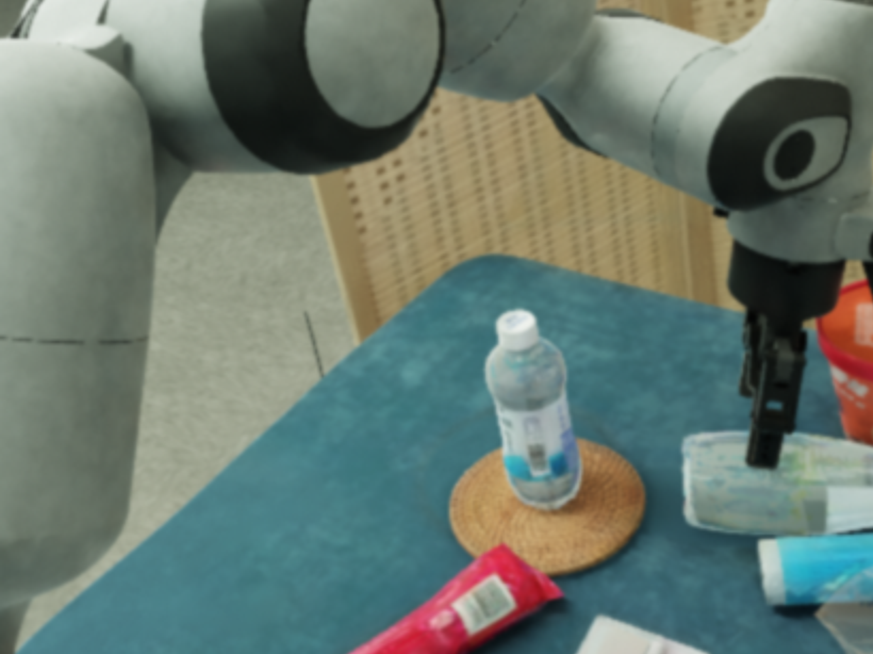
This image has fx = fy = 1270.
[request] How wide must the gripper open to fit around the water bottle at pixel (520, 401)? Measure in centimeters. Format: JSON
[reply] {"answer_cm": 5.5}
